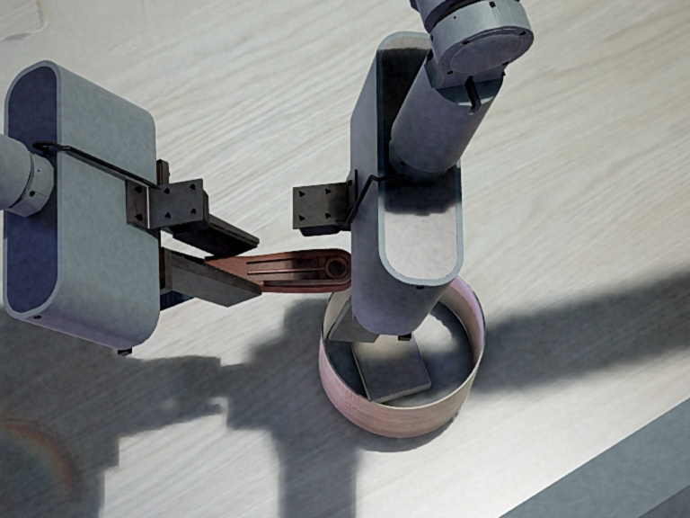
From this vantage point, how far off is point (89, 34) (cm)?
150 cm
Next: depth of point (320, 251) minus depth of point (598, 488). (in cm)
53 cm
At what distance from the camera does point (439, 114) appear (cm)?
102 cm
